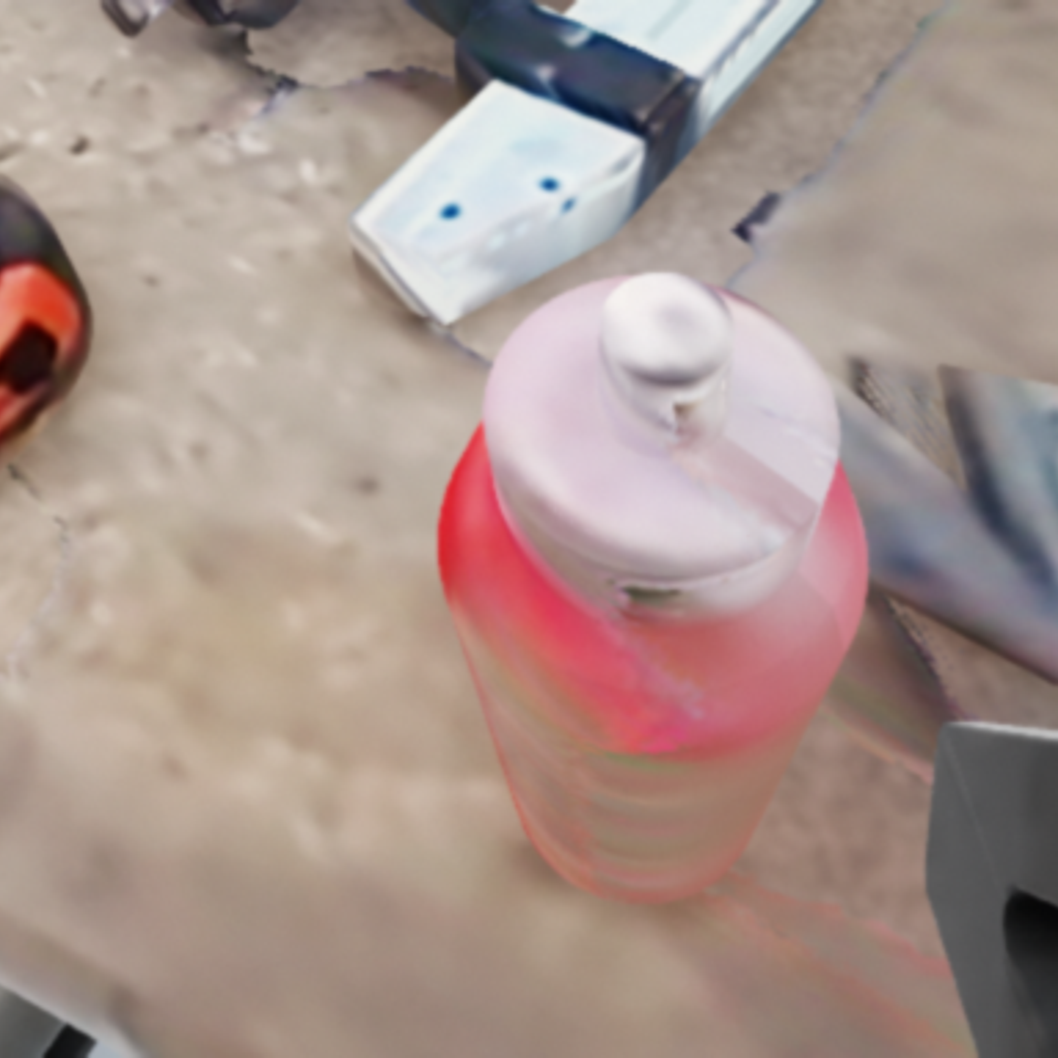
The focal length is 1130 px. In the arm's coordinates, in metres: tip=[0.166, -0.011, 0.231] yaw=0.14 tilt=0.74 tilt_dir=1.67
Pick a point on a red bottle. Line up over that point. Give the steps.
Red bottle: pixel (673, 770)
Going straight down, the gripper lands at: (457, 1006)
Offset right in the picture ≈ 0.034 m
Offset up in the picture ≈ 0.020 m
Picture right, in the arm's axes = (cos(yaw), sin(yaw)) = (cos(0.14), sin(0.14)) = (0.990, 0.140)
Picture up, in the arm's axes = (-sin(yaw), cos(yaw)) = (-0.140, 0.990)
Move = offset right · picture right + offset up · picture up = 0.034 · (0.990, 0.140) + 0.020 · (-0.140, 0.990) = (0.031, 0.025) m
Target = tip + move = (0.166, -0.011) + (0.031, 0.025) = (0.197, 0.014) m
Distance to move = √(0.031² + 0.025²) = 0.040 m
Already lined up (within 0.02 m)? 0.040 ≥ 0.02, so no
